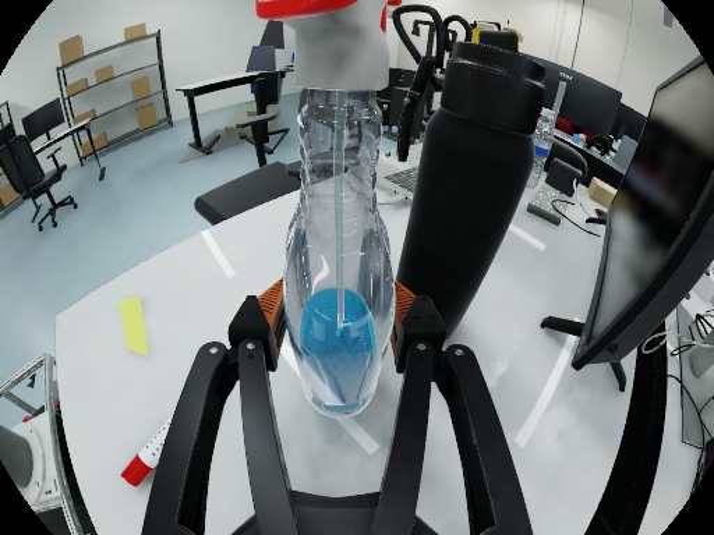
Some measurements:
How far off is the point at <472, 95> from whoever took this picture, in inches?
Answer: approx. 4.7 in
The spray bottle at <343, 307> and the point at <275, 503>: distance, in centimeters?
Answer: approx. 8.2 cm
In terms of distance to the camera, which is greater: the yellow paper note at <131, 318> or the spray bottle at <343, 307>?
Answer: the yellow paper note
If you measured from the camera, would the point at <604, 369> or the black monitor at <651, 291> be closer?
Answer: the black monitor at <651, 291>
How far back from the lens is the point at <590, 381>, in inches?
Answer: approx. 9.0 in
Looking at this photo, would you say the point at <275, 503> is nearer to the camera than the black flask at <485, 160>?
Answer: yes
